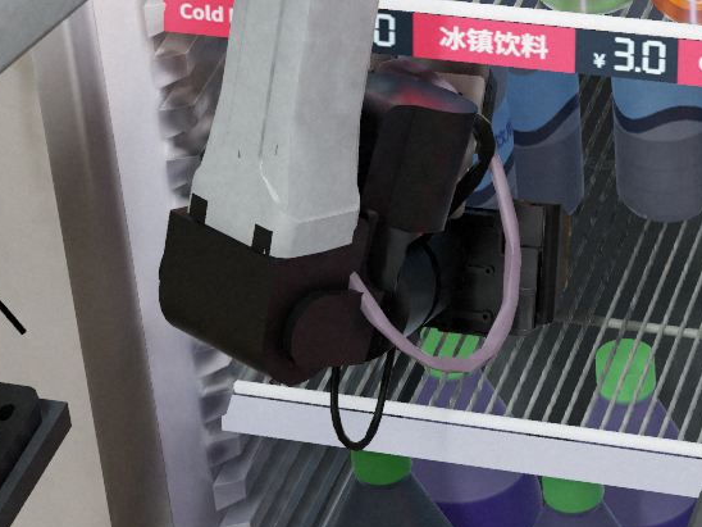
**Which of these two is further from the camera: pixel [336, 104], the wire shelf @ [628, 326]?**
wire shelf @ [628, 326]

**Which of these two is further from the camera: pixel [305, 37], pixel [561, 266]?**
pixel [561, 266]

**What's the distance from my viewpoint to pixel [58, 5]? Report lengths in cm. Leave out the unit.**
126

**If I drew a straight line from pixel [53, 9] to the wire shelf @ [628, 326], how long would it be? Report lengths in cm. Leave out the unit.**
53

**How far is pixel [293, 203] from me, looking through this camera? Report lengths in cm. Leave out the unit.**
140

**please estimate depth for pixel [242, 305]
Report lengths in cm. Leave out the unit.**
142

